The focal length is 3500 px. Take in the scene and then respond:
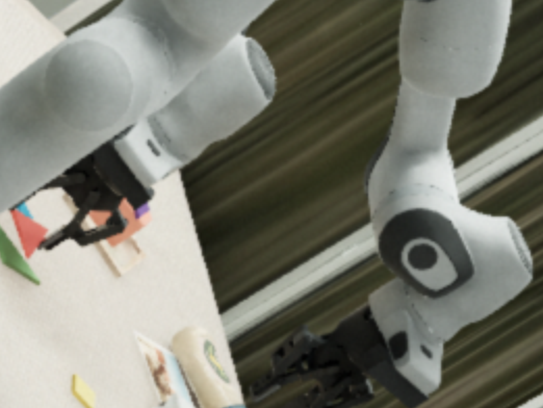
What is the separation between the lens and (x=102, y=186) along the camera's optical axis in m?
4.008

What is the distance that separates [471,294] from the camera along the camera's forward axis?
3782 mm

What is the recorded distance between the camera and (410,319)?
379.9 cm

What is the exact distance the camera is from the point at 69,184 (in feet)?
13.145

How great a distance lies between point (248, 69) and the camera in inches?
154.12

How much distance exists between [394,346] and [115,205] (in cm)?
41.2

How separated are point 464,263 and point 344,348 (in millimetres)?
182

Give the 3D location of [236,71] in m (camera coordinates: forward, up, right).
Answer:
(3.917, 0.148, -0.039)

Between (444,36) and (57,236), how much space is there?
25.45 inches

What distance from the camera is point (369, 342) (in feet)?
12.544

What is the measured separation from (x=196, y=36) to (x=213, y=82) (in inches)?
13.76

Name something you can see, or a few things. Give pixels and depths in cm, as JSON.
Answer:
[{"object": "photo card", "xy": [167, 384], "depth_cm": 425.0}, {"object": "mayonnaise bottle", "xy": [211, 396], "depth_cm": 428.4}]

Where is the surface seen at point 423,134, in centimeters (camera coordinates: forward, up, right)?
(380.4, 7.6, 16.4)

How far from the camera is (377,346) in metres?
3.786

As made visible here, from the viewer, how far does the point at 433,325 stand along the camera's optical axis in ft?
12.472
